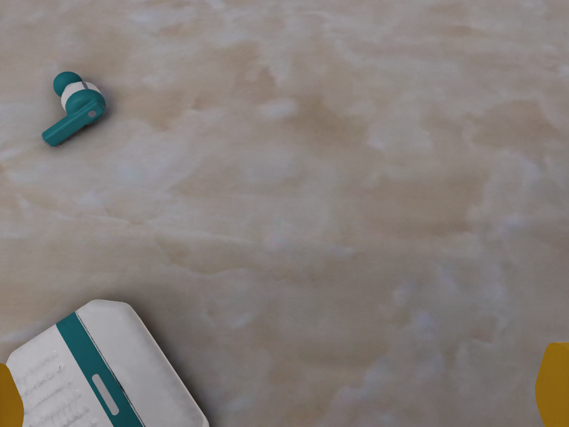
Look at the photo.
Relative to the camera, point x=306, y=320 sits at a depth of 0.184 m.
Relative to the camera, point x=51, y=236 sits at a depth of 0.200 m.
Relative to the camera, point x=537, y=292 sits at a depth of 0.189 m.
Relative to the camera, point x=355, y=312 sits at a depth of 0.185 m.
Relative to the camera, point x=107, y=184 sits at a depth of 0.212 m.
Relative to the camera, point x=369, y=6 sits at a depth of 0.265 m.
